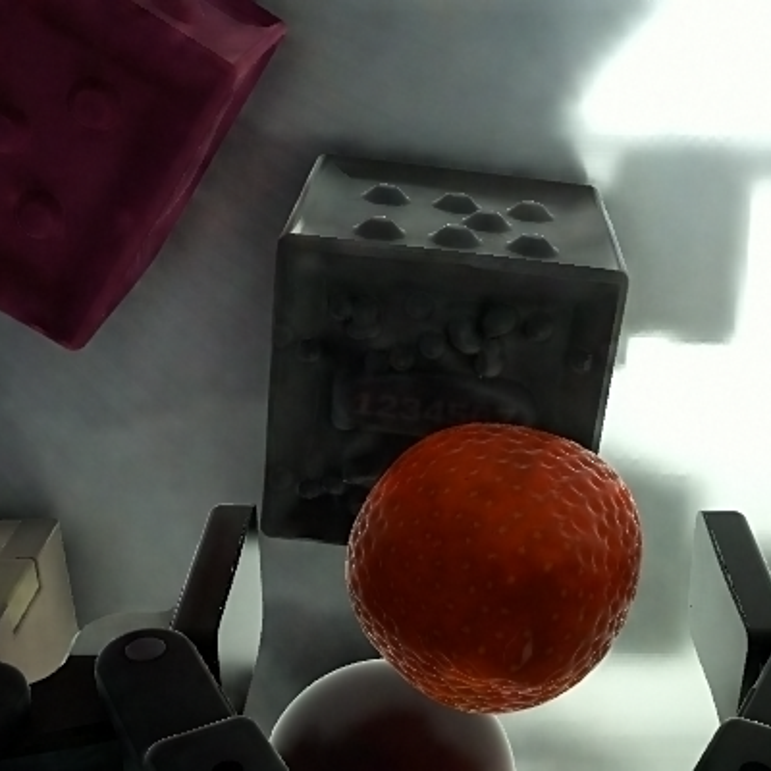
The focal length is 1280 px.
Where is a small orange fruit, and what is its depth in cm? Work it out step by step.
Position in the image: (438, 542)
Edges: (428, 696), (558, 435)
Size in the image = √((558 - 428)² + (696 - 435)²) = 292 px
True size ≈ 4.2 cm
Depth = focal length · true size / size in the image = 1280 · 4.2 / 292 = 18.4 cm
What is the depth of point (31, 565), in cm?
26.5
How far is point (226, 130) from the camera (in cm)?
24.4
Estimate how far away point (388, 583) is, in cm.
17.8
